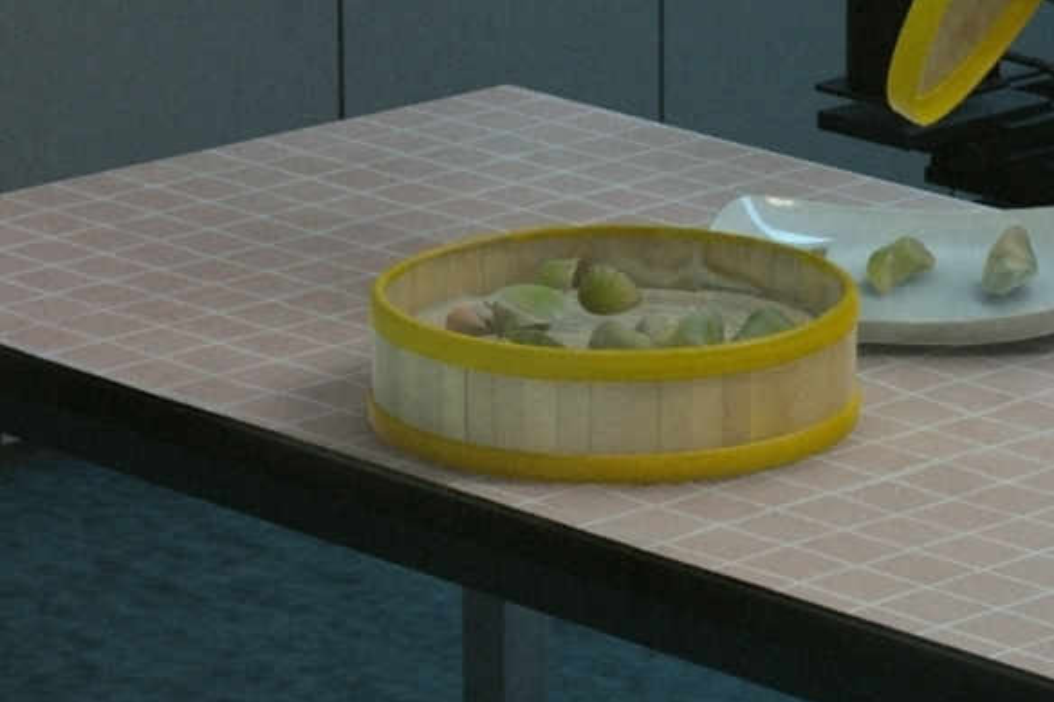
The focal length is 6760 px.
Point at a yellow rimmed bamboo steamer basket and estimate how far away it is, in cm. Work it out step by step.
Location: (715, 385)
Edges: (371, 355), (855, 355)
Apparent size = 855 - 371 = 484 px
Real size ≈ 25.0 cm
Distance = focal length * real size / apparent size = 6760 * 25.0 / 484 = 349.2 cm
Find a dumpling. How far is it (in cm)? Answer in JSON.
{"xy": [1011, 251], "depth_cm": 377.3}
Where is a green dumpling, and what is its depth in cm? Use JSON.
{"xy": [894, 266], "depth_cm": 377.1}
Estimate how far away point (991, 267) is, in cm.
376.4
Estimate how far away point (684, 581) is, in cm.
332.2
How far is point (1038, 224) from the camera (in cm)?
387.5
